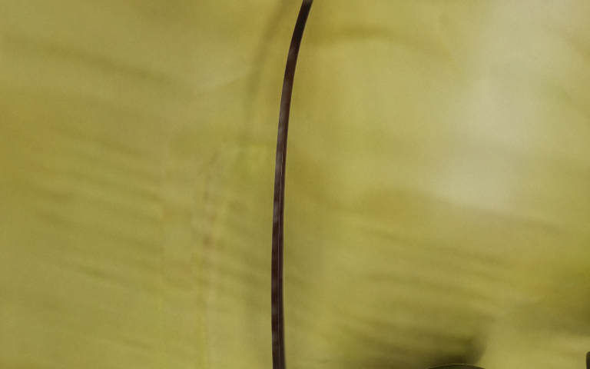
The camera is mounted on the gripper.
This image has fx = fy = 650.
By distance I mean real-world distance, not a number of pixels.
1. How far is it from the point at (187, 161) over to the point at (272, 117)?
Around 0.03 m.
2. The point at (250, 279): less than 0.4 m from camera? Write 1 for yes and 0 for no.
1
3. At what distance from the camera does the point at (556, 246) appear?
Roughly 0.19 m.
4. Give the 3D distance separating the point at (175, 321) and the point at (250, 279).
They're about 0.03 m apart.
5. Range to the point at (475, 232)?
0.19 m, roughly.
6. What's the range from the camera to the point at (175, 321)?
Close to 0.20 m.
